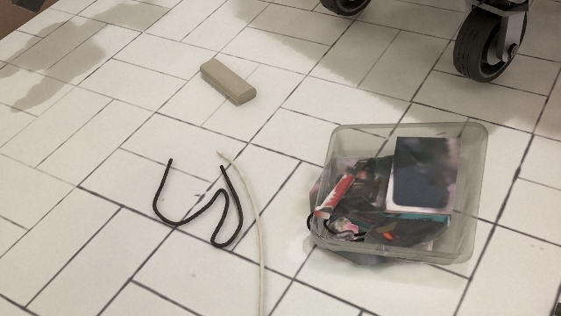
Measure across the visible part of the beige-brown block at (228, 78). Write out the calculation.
True span ~ 4.0 cm
Edges: (221, 89), (234, 72)
Span in the image = sqrt((234 - 221)**2 + (89 - 72)**2) = 21 px
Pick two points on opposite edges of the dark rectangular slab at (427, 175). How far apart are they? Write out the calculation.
True span ~ 9.1 cm
Edges: (391, 170), (456, 179)
Span in the image = sqrt((456 - 391)**2 + (179 - 170)**2) = 66 px
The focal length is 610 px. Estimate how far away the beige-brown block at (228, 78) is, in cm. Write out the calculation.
Distance = focal length * true span / span in the image = 610 * 4.0 / 21 = 116.2 cm
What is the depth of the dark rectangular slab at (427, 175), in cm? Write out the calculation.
Distance = focal length * true span / span in the image = 610 * 9.1 / 66 = 84.1 cm
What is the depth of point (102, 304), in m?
0.802
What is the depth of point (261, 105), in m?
1.064
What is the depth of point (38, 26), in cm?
135.5
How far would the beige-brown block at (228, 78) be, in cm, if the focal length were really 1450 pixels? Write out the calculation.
Distance = focal length * true span / span in the image = 1450 * 4.0 / 21 = 276.2 cm
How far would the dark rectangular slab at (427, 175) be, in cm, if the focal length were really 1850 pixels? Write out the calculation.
Distance = focal length * true span / span in the image = 1850 * 9.1 / 66 = 255.1 cm
